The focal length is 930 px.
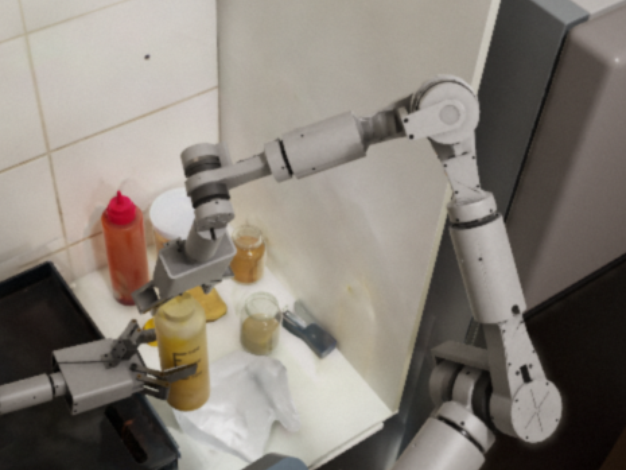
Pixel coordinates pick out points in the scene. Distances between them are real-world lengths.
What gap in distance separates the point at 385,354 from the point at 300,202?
31.9 centimetres

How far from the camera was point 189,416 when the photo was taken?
1.665 meters

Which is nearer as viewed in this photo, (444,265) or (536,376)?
(536,376)

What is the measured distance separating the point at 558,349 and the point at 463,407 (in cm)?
54.6

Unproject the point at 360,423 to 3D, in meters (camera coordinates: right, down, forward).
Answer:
(0.089, 0.356, 1.770)

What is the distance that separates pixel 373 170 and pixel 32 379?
60.4cm

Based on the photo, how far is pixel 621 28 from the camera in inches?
42.76

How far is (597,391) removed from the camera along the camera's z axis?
1.965m

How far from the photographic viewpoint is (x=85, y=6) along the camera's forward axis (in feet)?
4.963

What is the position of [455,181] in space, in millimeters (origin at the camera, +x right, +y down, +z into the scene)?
(155, -59, 1024)

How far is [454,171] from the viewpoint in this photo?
40.21 inches

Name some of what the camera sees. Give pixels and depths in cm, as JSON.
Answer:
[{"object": "crumpled white sheet", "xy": [245, 434], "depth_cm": 169.1}]

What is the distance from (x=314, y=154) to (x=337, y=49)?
1.314 ft

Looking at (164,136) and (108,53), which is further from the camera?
(164,136)

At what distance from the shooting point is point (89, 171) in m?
1.766

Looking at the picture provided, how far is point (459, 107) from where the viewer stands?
952mm

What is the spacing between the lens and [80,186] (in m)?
1.776

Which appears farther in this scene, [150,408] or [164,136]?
[164,136]
